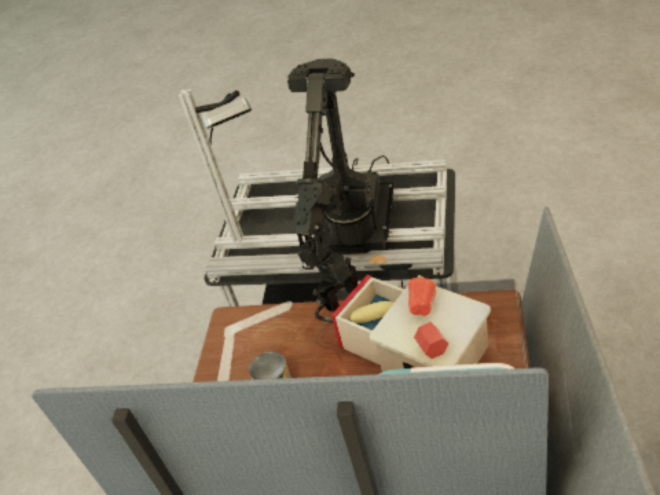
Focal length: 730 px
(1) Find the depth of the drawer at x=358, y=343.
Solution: Approximately 1.27 meters.
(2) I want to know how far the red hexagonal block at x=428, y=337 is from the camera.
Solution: Approximately 1.12 meters.
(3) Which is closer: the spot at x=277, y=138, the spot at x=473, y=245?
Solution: The spot at x=473, y=245.
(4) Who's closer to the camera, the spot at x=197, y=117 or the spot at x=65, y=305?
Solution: The spot at x=197, y=117.
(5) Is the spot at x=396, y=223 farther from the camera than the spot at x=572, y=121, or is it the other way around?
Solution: The spot at x=572, y=121.
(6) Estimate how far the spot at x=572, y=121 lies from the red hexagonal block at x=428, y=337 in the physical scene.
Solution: Approximately 1.96 meters.
